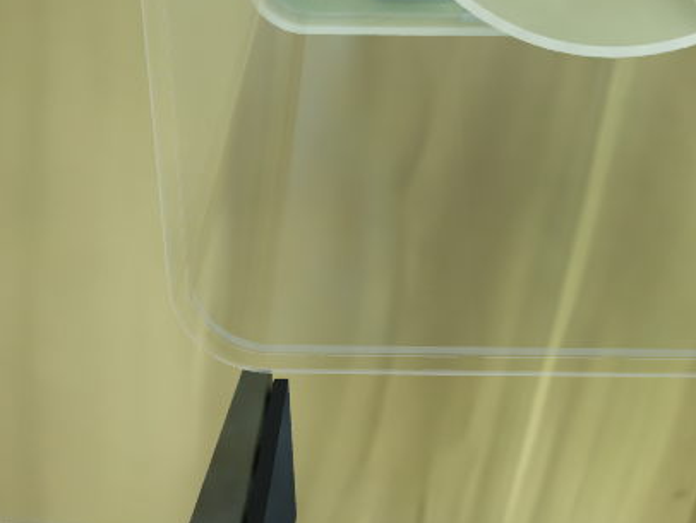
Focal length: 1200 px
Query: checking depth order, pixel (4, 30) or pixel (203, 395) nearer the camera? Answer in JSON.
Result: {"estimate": "pixel (4, 30)"}
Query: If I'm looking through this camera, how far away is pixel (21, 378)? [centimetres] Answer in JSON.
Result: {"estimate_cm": 51.7}
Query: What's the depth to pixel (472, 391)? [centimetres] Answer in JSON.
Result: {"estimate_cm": 50.8}
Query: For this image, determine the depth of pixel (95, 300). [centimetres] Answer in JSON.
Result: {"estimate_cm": 49.6}
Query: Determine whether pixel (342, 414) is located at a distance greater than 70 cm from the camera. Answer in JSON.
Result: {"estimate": false}
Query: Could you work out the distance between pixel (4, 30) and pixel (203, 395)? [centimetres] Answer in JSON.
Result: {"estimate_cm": 17.2}
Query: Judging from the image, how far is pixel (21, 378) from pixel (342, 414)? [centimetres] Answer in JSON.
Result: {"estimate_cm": 13.5}
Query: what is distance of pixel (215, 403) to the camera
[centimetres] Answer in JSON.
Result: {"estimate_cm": 51.8}
